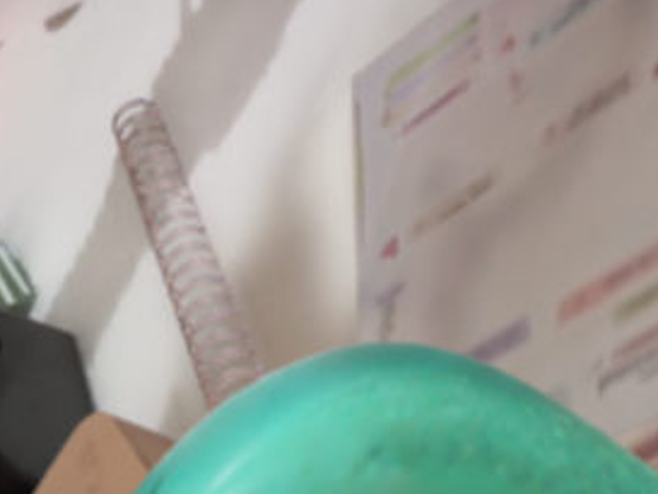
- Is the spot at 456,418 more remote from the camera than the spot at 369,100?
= No
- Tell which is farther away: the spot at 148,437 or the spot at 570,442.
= spot at 148,437
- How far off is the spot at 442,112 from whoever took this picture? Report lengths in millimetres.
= 565
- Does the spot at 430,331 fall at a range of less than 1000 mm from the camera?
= Yes
